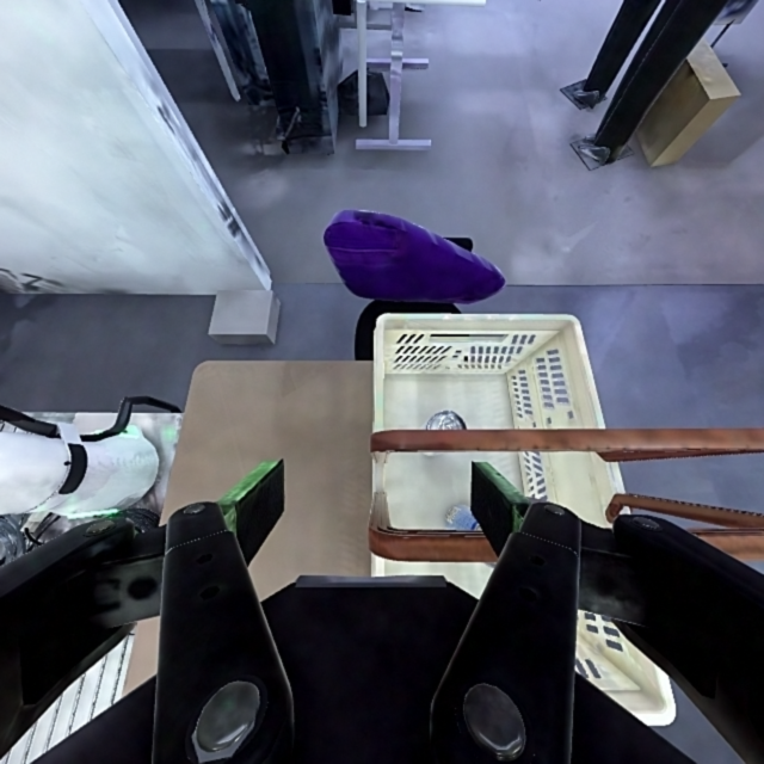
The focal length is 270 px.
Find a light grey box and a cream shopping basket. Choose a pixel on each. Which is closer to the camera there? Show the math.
Light grey box: at (232, 308), depth ≈ 142.7 cm
Cream shopping basket: at (411, 522), depth ≈ 43.3 cm
Compare the depths: 43.3 < 142.7
Closer to the camera: cream shopping basket
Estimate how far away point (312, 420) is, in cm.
48.9
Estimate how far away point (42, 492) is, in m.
0.382
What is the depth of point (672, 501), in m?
0.216
